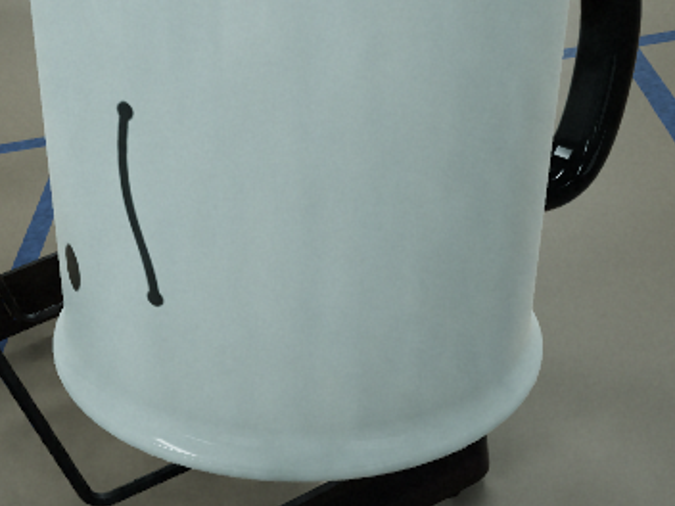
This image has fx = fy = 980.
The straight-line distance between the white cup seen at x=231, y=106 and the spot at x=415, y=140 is 2.4 cm.
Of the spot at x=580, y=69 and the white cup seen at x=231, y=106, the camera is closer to the white cup seen at x=231, y=106.
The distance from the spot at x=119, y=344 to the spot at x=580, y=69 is 11.0 cm.
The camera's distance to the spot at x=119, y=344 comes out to 14.7 cm.
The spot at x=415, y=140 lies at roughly 12.6 cm from the camera.
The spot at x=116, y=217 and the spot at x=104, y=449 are 15.0 cm apart.
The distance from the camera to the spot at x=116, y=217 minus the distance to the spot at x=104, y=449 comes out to -13.3 cm.
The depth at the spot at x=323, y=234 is 12.9 cm.
